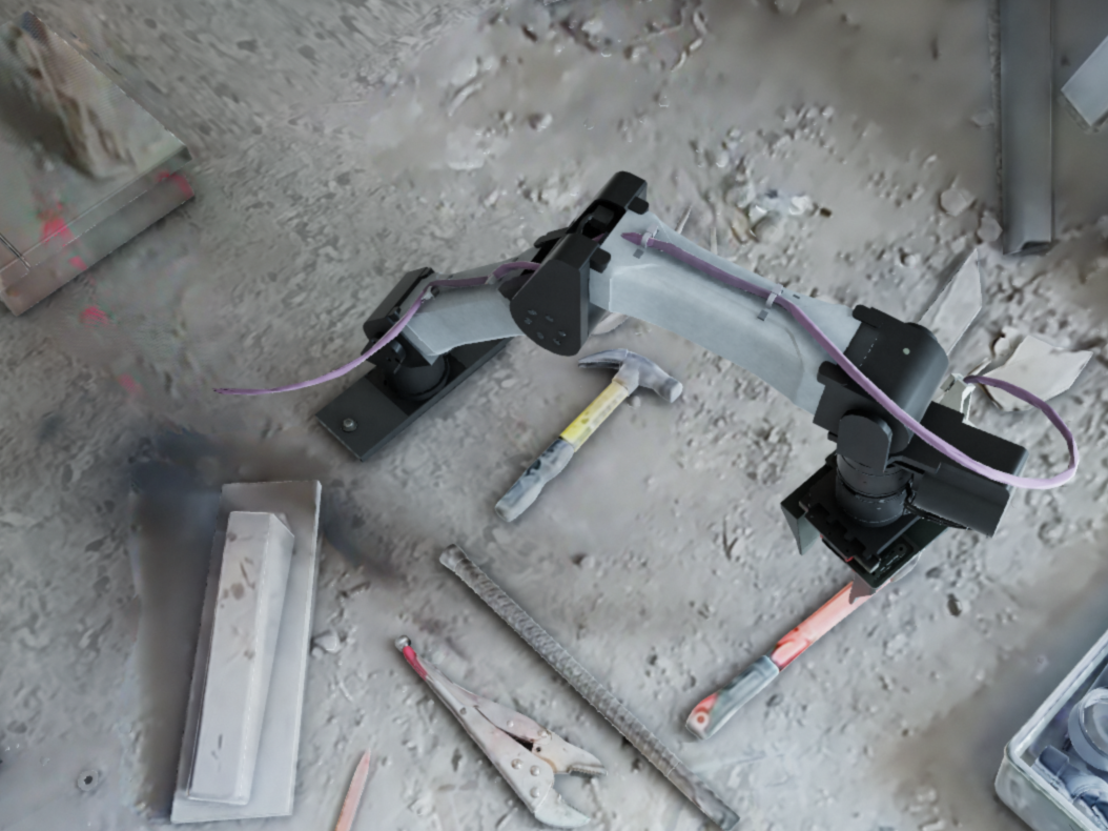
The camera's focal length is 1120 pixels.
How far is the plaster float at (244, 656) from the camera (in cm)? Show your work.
Actual size ≈ 31.3 cm
Edges: (230, 819), (260, 482)
Apparent size = sqrt((260 - 230)^2 + (819 - 482)^2) = 338 px
Depth = focal length * actual size / apparent size = 1120 * 31.3 / 338 = 103.7 cm
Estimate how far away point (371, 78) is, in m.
1.387
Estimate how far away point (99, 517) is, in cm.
110.5
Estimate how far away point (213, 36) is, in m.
1.433
